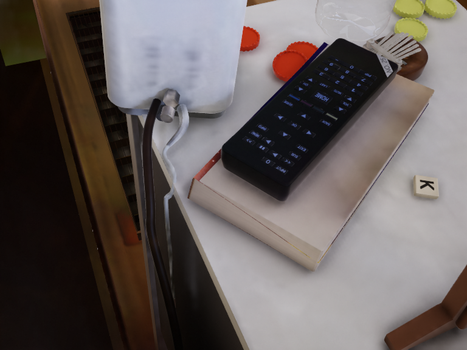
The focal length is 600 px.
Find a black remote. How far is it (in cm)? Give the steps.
Location: (331, 106)
Edge pixels: (282, 90), (339, 141)
Apparent span = √((339 - 282)² + (141 - 90)²) = 76 px
Physical span ≈ 5.8 cm
Depth = focal length · physical span / apparent span = 600 · 5.8 / 76 = 45.8 cm
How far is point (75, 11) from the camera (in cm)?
161.5
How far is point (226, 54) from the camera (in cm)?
43.5
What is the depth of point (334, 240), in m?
0.408
